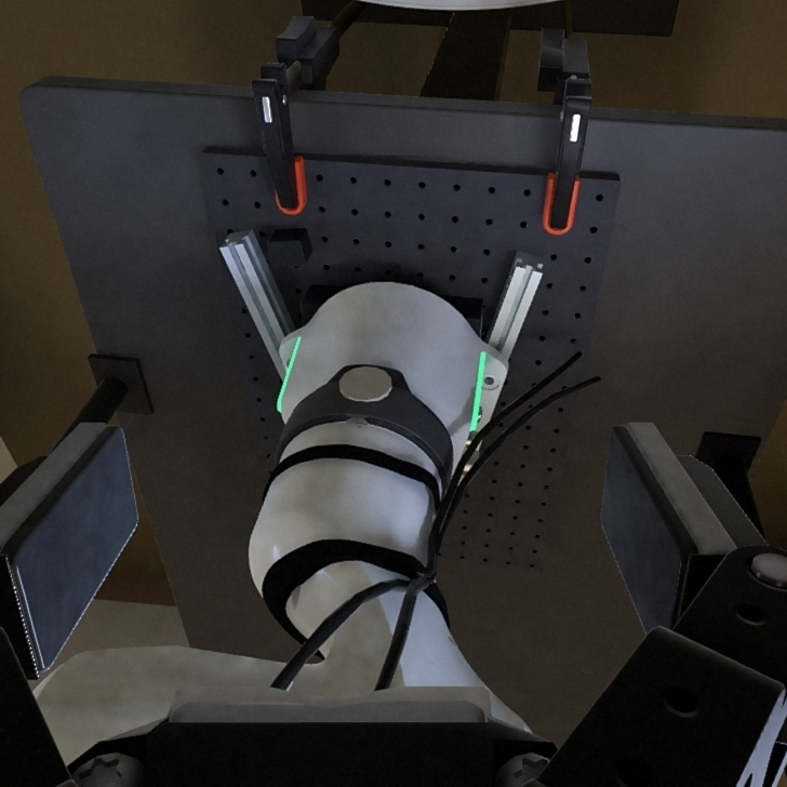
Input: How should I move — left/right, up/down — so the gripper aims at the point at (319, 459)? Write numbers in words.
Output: Left: forty-eight millimetres, down: one hundred forty-six millimetres.
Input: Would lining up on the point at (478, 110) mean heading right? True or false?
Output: True.
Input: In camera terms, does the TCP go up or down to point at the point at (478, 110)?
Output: Up.
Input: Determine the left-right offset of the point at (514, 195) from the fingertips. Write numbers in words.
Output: Right: eighty millimetres.
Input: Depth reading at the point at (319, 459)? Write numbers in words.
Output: Four hundred twenty-seven millimetres.
